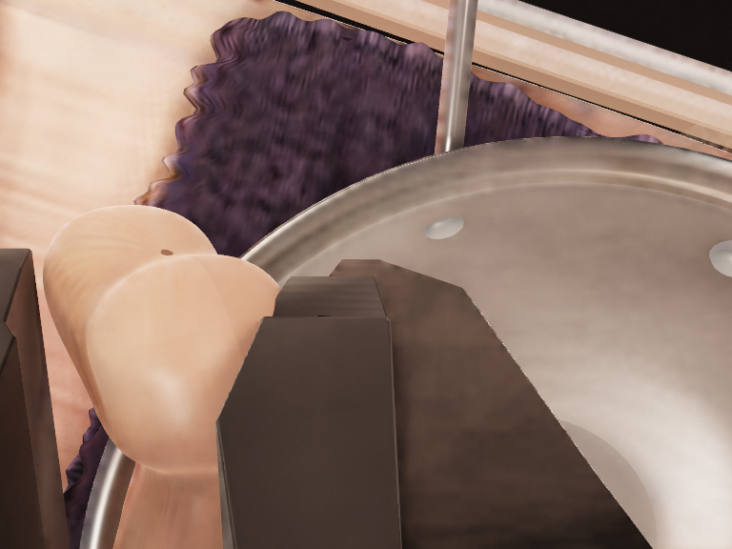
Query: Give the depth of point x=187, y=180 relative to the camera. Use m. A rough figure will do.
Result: The depth is 0.14 m.
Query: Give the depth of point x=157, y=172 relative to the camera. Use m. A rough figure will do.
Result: The depth is 0.15 m.
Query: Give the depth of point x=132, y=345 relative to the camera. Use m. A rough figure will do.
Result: The depth is 0.06 m.
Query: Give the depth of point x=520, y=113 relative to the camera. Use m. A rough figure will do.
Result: The depth is 0.13 m.
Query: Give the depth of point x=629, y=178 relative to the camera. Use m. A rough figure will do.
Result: The depth is 0.10 m.
